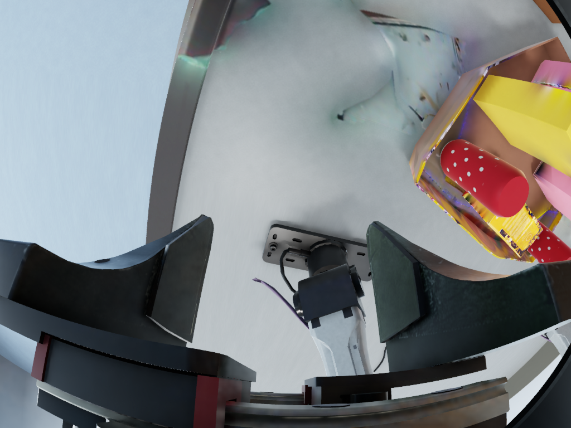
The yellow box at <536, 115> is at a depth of 19 cm.
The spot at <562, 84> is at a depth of 21 cm.
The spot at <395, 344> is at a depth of 11 cm.
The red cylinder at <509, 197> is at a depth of 22 cm.
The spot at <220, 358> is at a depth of 3 cm.
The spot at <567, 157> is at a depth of 18 cm.
